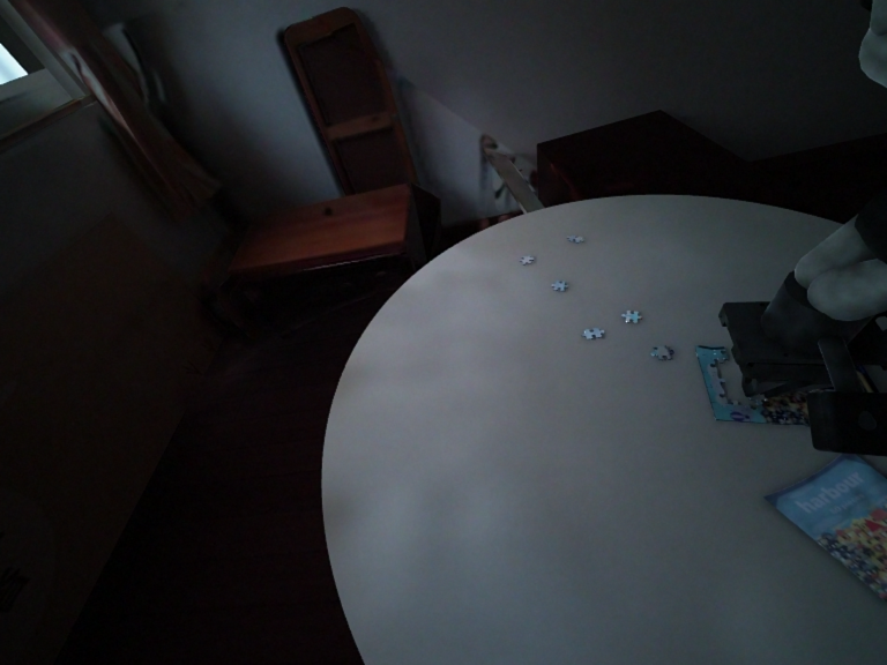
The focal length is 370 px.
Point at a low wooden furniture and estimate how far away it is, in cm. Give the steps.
Position in the image: (371, 232)
Edge pixels: (217, 289), (438, 240)
Span in the image = √((438 − 217)² + (289 − 240)²) = 226 px
Actual span ≈ 90.6 cm
Distance = focal length × actual span / span in the image = 370 × 90.6 / 226 = 148.3 cm
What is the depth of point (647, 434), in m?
0.390
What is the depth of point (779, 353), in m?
0.302
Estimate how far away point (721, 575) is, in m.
0.304
